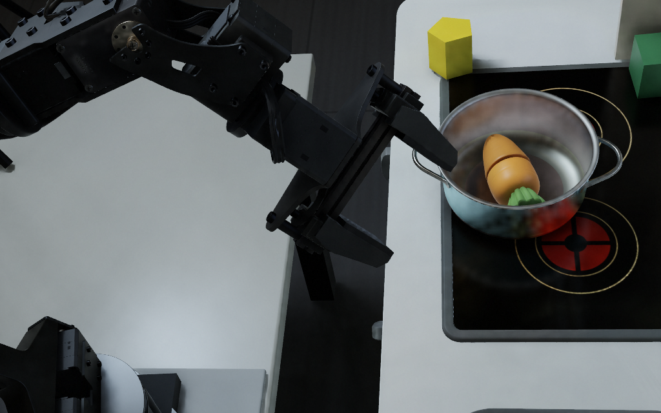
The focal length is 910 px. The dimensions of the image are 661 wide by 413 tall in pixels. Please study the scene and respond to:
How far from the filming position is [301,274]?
1.383 m

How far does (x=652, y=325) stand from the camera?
63.7cm

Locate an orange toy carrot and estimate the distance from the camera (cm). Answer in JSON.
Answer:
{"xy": [505, 149], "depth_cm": 70.4}

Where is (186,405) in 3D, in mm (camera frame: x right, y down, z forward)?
(-124, 172, 781)

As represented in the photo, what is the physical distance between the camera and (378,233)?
1412 mm

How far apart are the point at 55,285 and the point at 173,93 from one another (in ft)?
0.885

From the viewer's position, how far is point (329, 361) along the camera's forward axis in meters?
1.285

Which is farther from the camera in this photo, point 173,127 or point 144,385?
point 173,127

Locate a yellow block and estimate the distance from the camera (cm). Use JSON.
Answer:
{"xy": [445, 31], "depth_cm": 79.4}

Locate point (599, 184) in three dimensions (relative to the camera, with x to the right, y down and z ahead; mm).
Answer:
(213, -17, 719)

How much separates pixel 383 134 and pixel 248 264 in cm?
43.2

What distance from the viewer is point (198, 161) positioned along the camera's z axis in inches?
37.96

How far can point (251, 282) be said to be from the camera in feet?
2.817

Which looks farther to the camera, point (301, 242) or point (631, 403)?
point (631, 403)

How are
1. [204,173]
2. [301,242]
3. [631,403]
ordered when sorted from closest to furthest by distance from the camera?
[301,242] → [631,403] → [204,173]

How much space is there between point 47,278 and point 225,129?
0.245 m

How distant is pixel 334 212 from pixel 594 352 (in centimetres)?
26.7

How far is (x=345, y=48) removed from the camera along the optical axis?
168.4cm

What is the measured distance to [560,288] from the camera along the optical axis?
2.183 feet
